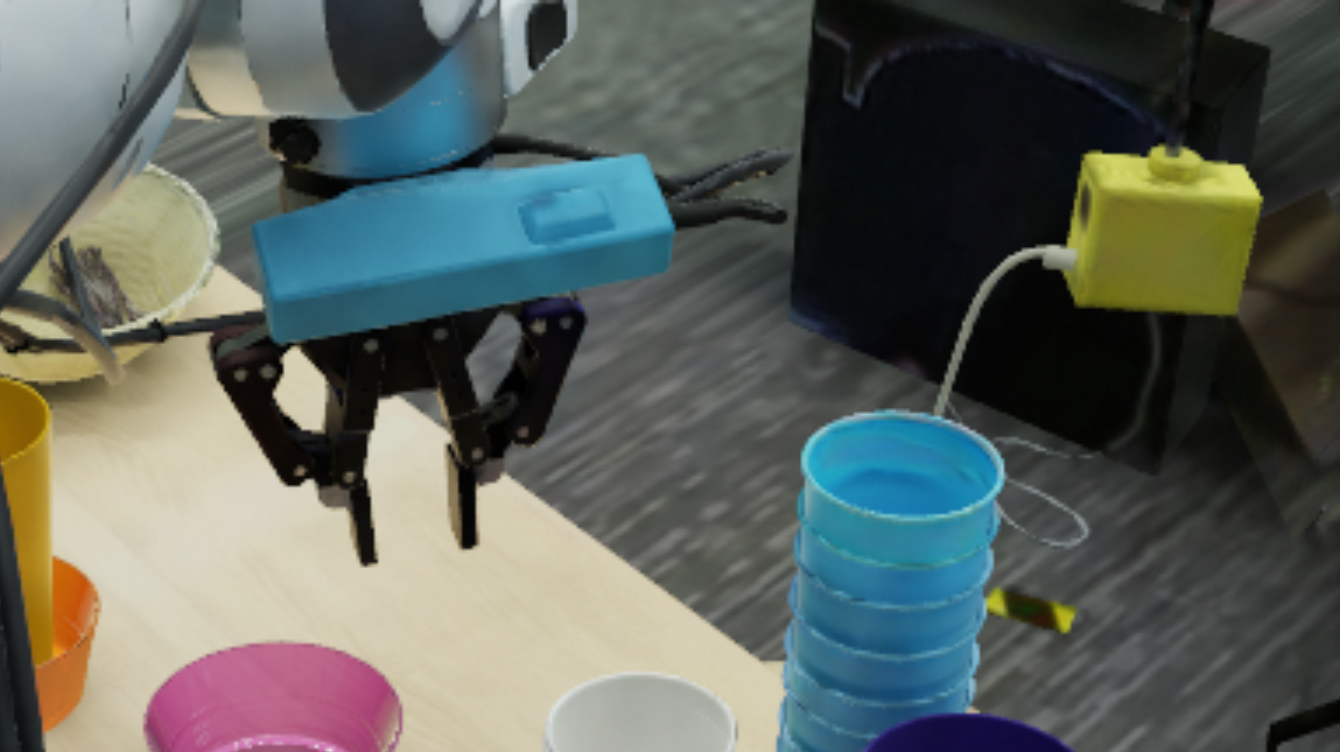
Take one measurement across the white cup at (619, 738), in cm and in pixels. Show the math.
True span ≈ 7.9 cm
Edge pixels: (546, 738), (737, 738)
Span in pixels = 737 - 546 = 191 px
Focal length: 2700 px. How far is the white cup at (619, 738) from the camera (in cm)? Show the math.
Depth = focal length · true span / span in pixels = 2700 · 7.9 / 191 = 111.7 cm
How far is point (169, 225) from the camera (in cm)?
164.1
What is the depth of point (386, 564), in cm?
142.3
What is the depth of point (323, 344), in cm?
96.7
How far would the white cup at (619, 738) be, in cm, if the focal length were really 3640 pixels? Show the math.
Depth = focal length · true span / span in pixels = 3640 · 7.9 / 191 = 150.6 cm
